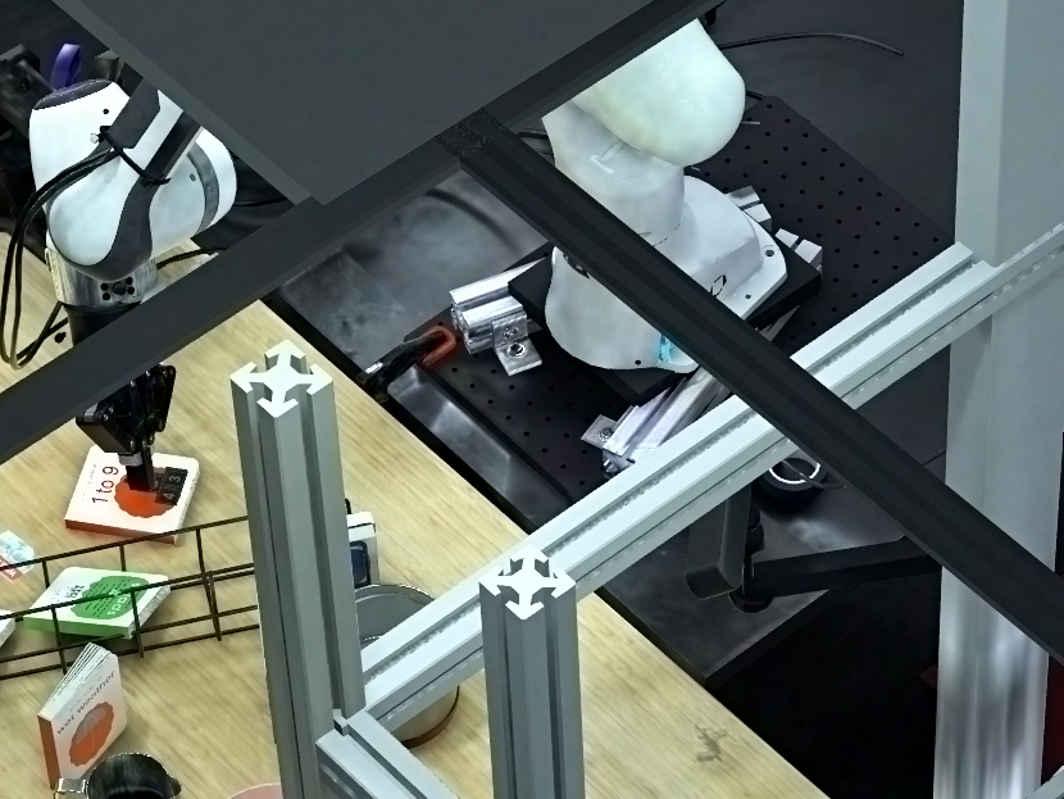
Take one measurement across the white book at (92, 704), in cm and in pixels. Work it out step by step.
Actual size ≈ 10.2 cm
Edges: (47, 768), (119, 668)
Apparent size = √((119 − 47)² + (768 − 668)²) = 123 px
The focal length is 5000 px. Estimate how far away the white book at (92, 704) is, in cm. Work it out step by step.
Depth = focal length × actual size / apparent size = 5000 × 10.2 / 123 = 414.6 cm
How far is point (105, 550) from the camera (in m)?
4.347
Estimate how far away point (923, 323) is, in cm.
335.4
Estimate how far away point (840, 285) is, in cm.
455.0
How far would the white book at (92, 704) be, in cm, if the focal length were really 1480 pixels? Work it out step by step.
Depth = focal length × actual size / apparent size = 1480 × 10.2 / 123 = 122.7 cm
